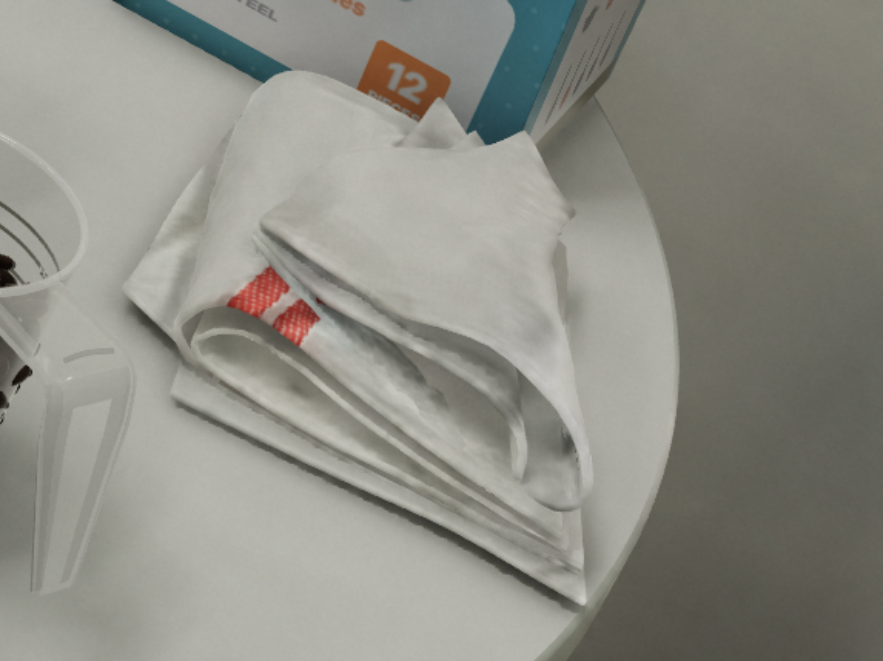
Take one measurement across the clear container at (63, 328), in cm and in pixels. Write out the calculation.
True size ≈ 10.7 cm
Endpoints: (63, 180), (63, 588)
Apparent size = 588 − 180 = 408 px
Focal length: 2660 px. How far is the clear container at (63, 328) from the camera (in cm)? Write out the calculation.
Depth = focal length × true size / apparent size = 2660 × 10.7 / 408 = 69.8 cm
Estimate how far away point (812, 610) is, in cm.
151.5
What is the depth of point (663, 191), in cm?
144.7
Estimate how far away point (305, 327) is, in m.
0.763
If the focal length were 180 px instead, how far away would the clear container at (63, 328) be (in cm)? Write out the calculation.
Depth = focal length × true size / apparent size = 180 × 10.7 / 408 = 4.7 cm
